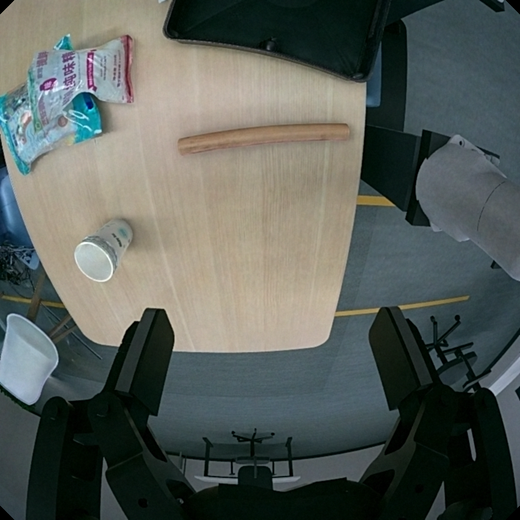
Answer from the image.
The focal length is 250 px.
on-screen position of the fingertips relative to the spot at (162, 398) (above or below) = Above.
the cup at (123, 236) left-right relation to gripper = Left.
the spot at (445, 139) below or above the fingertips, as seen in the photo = Above.
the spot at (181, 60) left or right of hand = Left.
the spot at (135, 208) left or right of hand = Left.
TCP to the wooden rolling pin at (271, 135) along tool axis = 0.273 meters.
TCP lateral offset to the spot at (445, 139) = Right: 0.299 meters.
